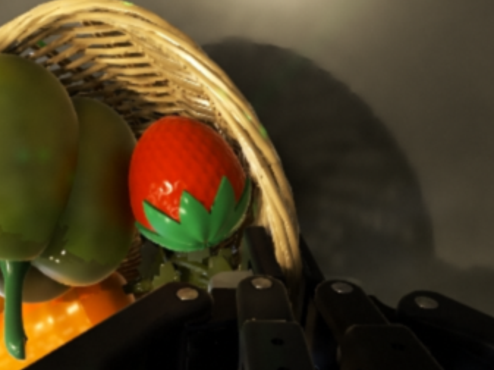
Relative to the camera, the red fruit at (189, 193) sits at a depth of 0.17 m.
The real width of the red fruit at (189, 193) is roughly 0.04 m.
